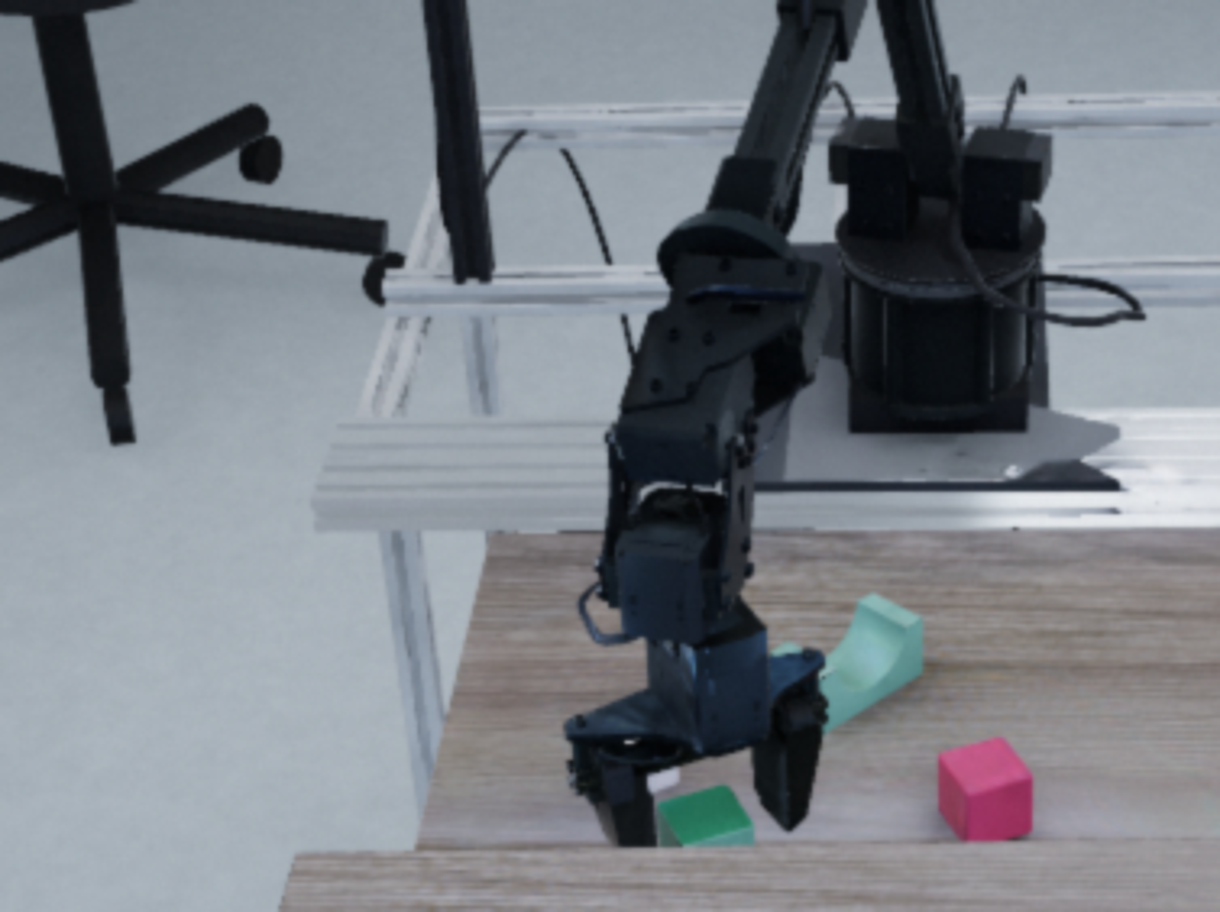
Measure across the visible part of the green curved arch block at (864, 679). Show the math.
Actual span ≈ 5.9 cm
Edge pixels: (837, 727), (905, 611)
Apparent span = √((905 − 837)² + (727 − 611)²) = 134 px
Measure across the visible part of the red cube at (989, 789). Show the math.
Actual span ≈ 3.8 cm
Edge pixels: (938, 789), (1032, 789)
Apparent span = 1032 − 938 = 94 px
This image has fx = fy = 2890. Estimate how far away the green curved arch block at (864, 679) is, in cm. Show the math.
Distance from the camera = focal length × actual span ÷ apparent span = 2890 × 5.9 ÷ 134 = 127.2 cm
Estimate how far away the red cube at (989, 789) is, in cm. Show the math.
Distance from the camera = focal length × actual span ÷ apparent span = 2890 × 3.8 ÷ 94 = 116.8 cm
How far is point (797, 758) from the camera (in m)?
1.059
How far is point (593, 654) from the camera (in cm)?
127.1
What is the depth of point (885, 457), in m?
1.384
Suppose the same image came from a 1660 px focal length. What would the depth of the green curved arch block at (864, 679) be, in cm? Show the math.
Distance from the camera = focal length × actual span ÷ apparent span = 1660 × 5.9 ÷ 134 = 73.1 cm
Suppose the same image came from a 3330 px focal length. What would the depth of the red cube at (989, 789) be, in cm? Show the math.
Distance from the camera = focal length × actual span ÷ apparent span = 3330 × 3.8 ÷ 94 = 134.6 cm
